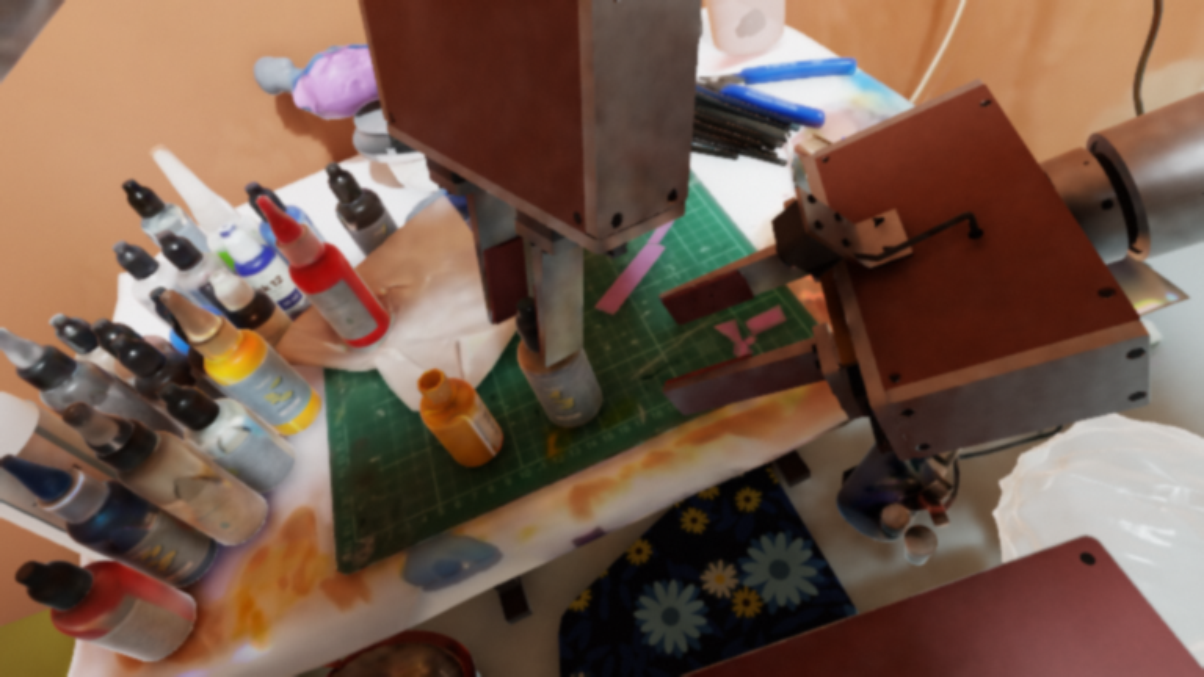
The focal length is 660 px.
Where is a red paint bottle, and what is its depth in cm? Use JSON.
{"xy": [146, 602], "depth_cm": 32.8}
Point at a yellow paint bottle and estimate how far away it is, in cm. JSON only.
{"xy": [281, 392], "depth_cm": 39.9}
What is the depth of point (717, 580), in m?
0.990
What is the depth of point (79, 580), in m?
0.305
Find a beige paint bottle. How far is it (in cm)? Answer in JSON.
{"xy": [215, 499], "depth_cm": 35.3}
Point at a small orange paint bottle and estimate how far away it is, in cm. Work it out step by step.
Location: (474, 430)
Endpoints: (434, 434), (480, 398)
Apparent size = √((480 − 434)² + (434 − 398)²) = 58 px
Physical size ≈ 3.0 cm
Depth = focal length × physical size / apparent size = 660 × 3.0 / 58 = 34.1 cm
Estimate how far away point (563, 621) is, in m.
1.006
